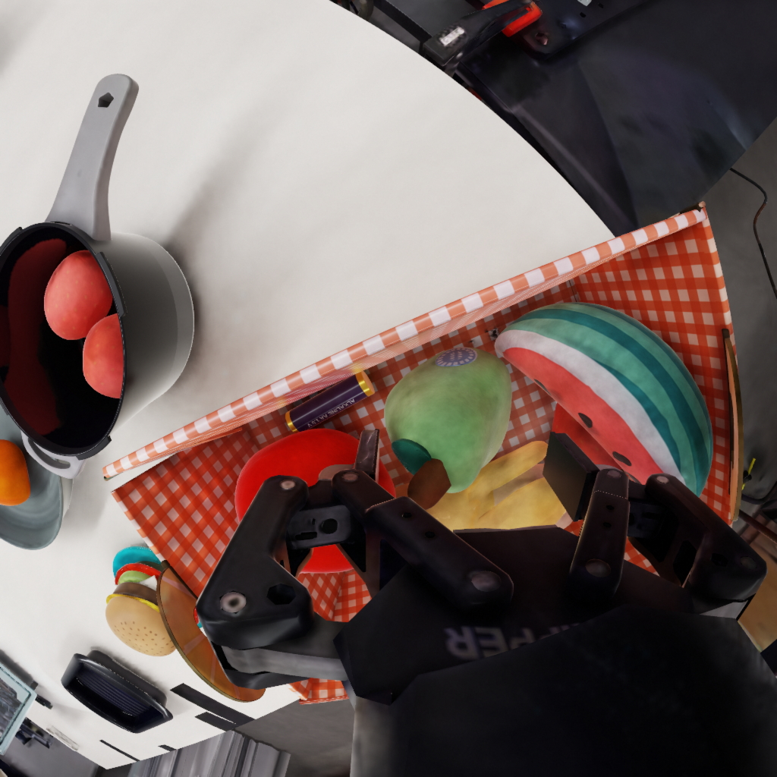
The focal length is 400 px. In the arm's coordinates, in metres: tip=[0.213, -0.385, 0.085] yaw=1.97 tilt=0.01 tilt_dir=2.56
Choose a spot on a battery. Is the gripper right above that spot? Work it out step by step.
Battery: at (319, 404)
Where the gripper would land: (448, 410)
Gap right in the image: about -0.070 m
Gap up in the image: about 0.001 m
Image right, in the arm's axes = (cos(yaw), sin(yaw)) = (cos(1.97), sin(1.97)) = (-0.389, 0.921)
Image up, in the arm's axes = (-sin(yaw), cos(yaw)) = (-0.921, -0.389)
Move = gap right * image right + gap up * image up = -0.070 * (-0.389, 0.921) + 0.001 * (-0.921, -0.389) = (0.026, -0.065) m
New position = tip + move = (0.213, -0.385) + (0.026, -0.065) = (0.239, -0.450) m
Length of the move = sqrt(0.026^2 + (-0.065)^2) = 0.070 m
Lined up (within 0.02 m)? 0.070 >= 0.02, so no
